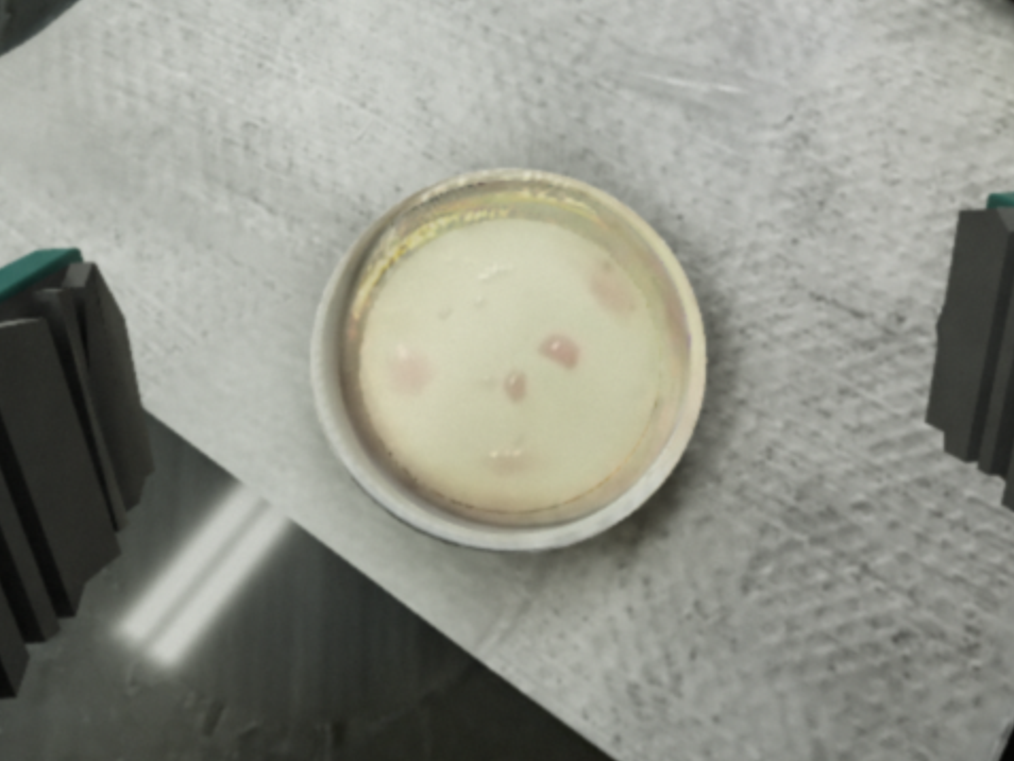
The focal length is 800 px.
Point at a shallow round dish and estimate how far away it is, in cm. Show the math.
Pixel: (519, 432)
Edges: (310, 360), (705, 360)
Span in pixels = 705 − 310 = 395 px
Actual span ≈ 6.3 cm
Distance = focal length × actual span / span in pixels = 800 × 6.3 / 395 = 12.8 cm
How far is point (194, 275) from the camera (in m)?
0.148
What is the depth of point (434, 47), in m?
0.157
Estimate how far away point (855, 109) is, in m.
0.152
